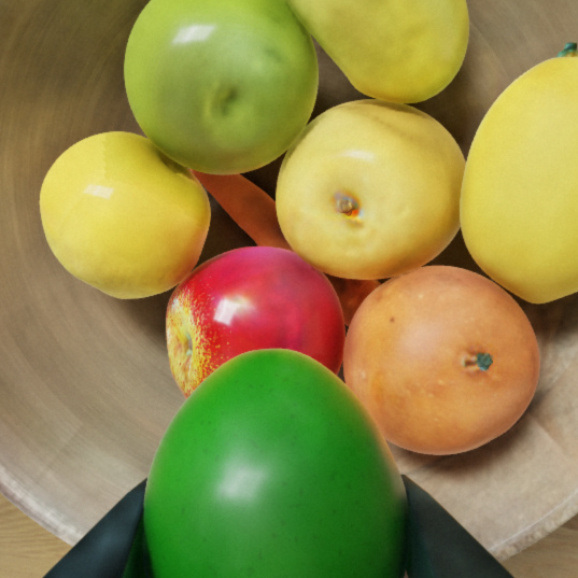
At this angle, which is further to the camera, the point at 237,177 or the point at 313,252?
the point at 237,177

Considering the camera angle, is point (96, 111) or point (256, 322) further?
point (96, 111)

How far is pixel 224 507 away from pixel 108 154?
16.1cm

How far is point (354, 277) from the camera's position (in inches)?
10.82

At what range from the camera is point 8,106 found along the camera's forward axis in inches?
10.67

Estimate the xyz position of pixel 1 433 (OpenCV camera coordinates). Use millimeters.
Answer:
(-114, 57, 259)

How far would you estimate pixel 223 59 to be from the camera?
236 millimetres

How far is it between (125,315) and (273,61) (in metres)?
0.142

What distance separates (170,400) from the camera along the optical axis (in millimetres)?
313

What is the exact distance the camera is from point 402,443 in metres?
0.260

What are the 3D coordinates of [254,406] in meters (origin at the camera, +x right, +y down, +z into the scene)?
(-0.008, 0.026, 0.148)

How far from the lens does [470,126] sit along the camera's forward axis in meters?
0.307

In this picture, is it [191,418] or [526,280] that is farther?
[526,280]

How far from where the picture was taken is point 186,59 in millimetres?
235

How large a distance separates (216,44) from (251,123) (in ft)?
0.100

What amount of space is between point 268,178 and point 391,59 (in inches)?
3.90

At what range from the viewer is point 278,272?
0.266 meters

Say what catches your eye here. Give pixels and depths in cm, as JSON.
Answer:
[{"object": "green lemon", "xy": [302, 513], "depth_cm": 13.6}, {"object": "yellow round fruit", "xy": [388, 155], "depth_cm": 24.6}, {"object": "orange fruit", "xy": [416, 355], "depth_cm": 24.0}]
